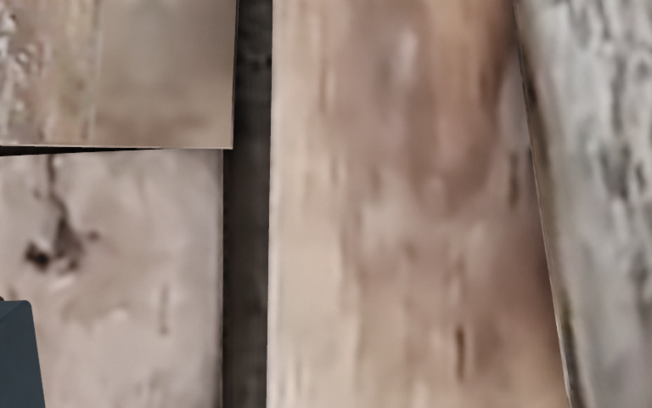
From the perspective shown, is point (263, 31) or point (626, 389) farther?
point (263, 31)

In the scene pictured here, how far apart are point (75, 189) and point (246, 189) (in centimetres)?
3.7

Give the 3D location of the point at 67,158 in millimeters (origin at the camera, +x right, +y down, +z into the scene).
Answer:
(-56, -10, 144)

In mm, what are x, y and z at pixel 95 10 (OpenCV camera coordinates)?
(-50, -42, 144)

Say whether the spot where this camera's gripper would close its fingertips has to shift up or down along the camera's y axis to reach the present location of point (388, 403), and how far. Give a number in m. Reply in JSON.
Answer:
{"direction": "down", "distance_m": 0.022}

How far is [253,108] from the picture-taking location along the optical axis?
14.8 centimetres

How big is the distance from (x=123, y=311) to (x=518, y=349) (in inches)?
3.33

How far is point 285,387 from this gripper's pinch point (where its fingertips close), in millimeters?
68

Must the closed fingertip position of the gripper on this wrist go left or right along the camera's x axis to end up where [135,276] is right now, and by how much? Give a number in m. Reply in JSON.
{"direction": "left", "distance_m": 0.045}

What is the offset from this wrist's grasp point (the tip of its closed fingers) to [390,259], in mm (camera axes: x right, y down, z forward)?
(10, -8, 63)

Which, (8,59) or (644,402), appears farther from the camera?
(8,59)

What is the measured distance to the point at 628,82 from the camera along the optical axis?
12.6cm

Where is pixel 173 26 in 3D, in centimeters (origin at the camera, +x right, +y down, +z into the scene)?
(-3.3, -3.8, 14.3)

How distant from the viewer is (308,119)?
5.45 inches

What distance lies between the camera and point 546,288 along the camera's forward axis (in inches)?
5.50

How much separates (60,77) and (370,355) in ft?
0.29

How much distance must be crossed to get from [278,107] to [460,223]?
0.148 feet

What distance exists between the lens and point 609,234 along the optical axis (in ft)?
0.41

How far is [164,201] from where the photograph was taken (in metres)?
0.14

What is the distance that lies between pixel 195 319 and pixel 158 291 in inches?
0.40

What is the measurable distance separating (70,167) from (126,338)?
3.9 cm

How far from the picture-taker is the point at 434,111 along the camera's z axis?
139 millimetres

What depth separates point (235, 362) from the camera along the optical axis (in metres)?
0.15

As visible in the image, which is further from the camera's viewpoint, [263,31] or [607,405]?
[263,31]

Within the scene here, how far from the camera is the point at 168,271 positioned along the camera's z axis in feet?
0.47
